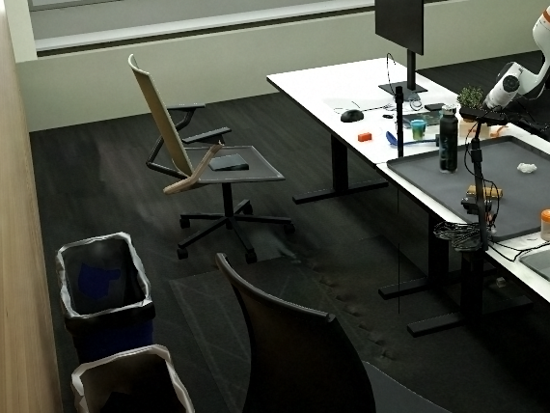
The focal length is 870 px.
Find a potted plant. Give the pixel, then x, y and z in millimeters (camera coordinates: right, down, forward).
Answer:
[467,99], at (846, -469, 3826)

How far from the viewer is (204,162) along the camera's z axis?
4.22 meters

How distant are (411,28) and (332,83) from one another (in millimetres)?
620

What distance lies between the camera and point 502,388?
3.42 metres

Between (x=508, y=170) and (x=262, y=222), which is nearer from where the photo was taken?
(x=508, y=170)

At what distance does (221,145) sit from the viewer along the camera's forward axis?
13.849 feet

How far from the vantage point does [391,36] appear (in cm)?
453.5

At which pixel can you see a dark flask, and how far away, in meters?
(446, 162), 3.449 meters

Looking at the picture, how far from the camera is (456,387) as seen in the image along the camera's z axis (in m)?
3.44

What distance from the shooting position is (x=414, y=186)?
133.21 inches

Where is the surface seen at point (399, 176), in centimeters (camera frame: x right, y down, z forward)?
(49.9, -12.1, 347.7)

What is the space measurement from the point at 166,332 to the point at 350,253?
110.6cm

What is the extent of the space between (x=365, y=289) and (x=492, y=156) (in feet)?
3.15

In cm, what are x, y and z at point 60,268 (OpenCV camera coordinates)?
(-72.8, 21.1, 296.1)

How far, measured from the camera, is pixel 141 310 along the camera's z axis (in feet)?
8.86

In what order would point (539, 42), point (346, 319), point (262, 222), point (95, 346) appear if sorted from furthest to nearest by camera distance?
1. point (262, 222)
2. point (346, 319)
3. point (539, 42)
4. point (95, 346)

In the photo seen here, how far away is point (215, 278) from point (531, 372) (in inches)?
63.80

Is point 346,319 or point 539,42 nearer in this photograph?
point 539,42

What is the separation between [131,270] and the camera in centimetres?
300.7
